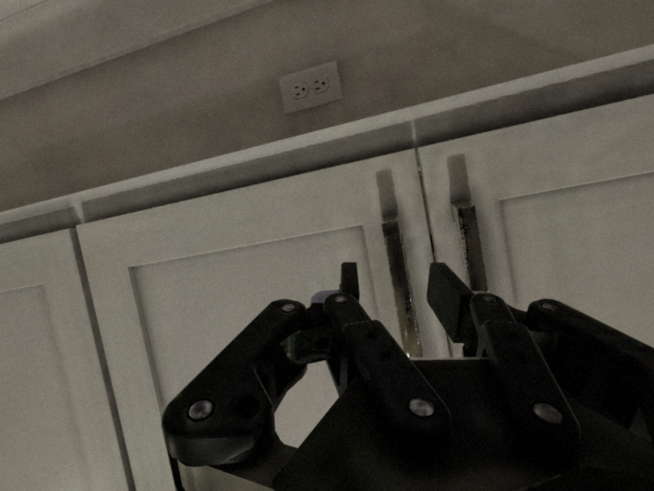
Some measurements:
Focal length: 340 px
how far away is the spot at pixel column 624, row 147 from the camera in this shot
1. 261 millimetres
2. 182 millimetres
1
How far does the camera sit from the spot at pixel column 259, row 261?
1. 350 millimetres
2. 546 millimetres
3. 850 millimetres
1
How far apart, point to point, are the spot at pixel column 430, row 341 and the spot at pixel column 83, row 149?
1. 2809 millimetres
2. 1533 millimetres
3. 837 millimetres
3
